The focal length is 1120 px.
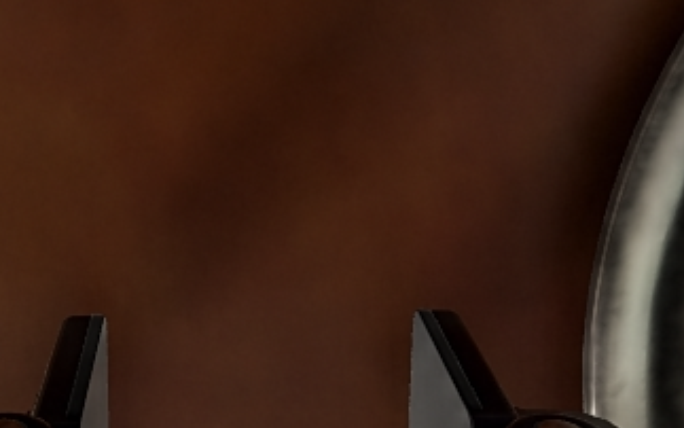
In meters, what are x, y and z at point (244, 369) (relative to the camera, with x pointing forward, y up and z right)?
(0.178, -0.024, -0.016)

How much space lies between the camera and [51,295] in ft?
0.56

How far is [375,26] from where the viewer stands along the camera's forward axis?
0.537 feet

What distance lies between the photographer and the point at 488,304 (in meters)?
0.18

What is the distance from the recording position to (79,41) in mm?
159

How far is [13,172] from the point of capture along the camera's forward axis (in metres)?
0.16

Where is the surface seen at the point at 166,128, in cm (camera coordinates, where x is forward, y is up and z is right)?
(16.4, 1.3, -2.6)

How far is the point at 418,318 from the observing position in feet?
0.54

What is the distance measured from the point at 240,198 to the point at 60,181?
1.08 inches

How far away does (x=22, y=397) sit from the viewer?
0.17 meters

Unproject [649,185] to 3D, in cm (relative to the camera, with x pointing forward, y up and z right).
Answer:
(16.3, 0.4, 4.3)

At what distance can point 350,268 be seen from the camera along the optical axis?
0.573ft

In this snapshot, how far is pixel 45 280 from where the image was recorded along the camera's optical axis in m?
0.17
